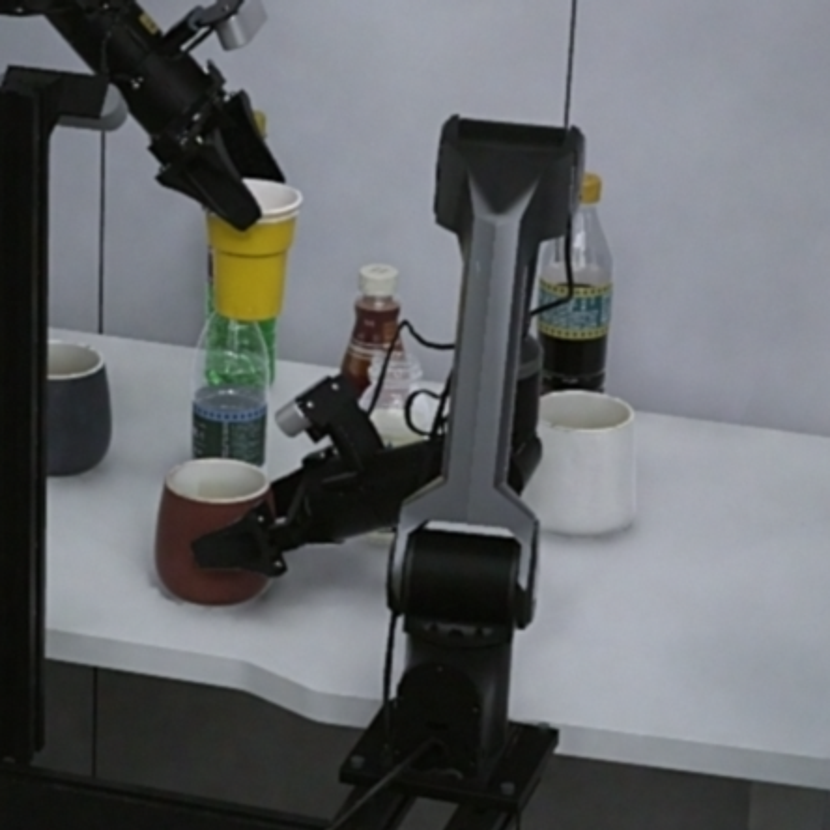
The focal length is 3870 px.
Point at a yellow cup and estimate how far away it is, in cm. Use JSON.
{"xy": [260, 266], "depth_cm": 278.3}
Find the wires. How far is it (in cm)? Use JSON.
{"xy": [350, 814], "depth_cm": 251.4}
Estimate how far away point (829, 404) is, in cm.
321.8
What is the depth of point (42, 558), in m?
2.606
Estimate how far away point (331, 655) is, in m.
2.804
